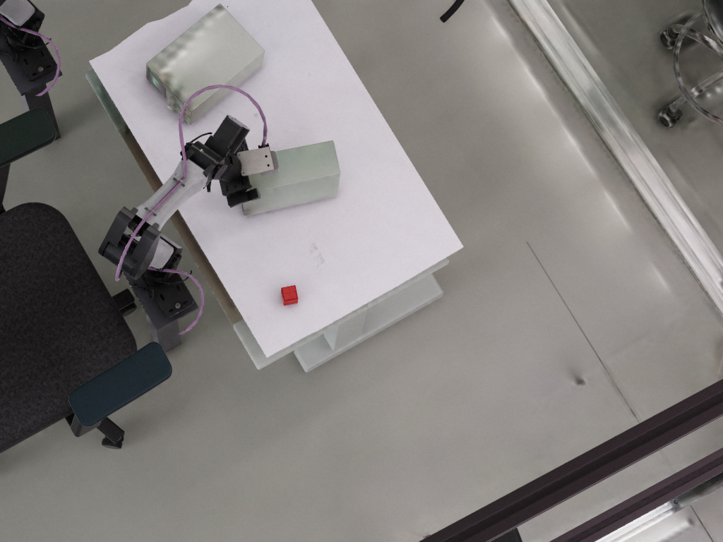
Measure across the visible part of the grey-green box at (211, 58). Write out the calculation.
Real size ≈ 23.4 cm
Edge pixels: (164, 97), (246, 30)
Size in the image = √((246 - 164)² + (97 - 30)²) = 106 px
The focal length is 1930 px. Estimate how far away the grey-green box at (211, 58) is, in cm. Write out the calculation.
Distance from the camera = focal length · real size / size in the image = 1930 · 23.4 / 106 = 426.1 cm
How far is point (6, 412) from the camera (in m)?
4.235
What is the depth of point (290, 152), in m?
4.115
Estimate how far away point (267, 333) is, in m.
4.165
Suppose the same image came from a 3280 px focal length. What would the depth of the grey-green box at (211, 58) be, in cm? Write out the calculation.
Distance from the camera = focal length · real size / size in the image = 3280 · 23.4 / 106 = 724.1 cm
